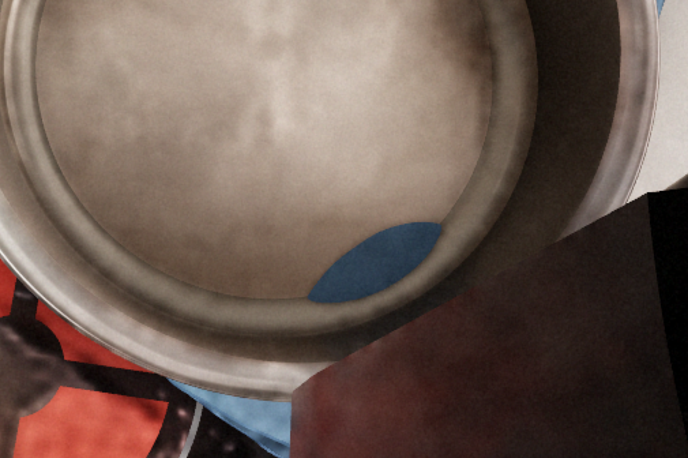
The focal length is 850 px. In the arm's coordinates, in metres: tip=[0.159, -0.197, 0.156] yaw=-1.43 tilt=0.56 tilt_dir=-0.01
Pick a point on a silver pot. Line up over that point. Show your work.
Silver pot: at (226, 2)
Going straight down, the gripper lands at: (132, 367)
Gap right in the picture ≈ 0.015 m
Gap up in the picture ≈ 0.060 m
Picture right, in the arm's axes = (cos(yaw), sin(yaw)) = (cos(-1.43), sin(-1.43)) = (0.140, -0.990)
Picture up, in the arm's axes = (-sin(yaw), cos(yaw)) = (0.990, 0.140)
Move = gap right × picture right + gap up × picture up = 0.015 × (0.140, -0.990) + 0.060 × (0.990, 0.140) = (0.061, -0.006) m
Target = tip + move = (0.159, -0.197) + (0.061, -0.006) = (0.220, -0.203) m
Length of the move = √(0.061² + (-0.006)²) = 0.061 m
Lined up already (within 0.02 m)? 0.061 ≥ 0.02, so no
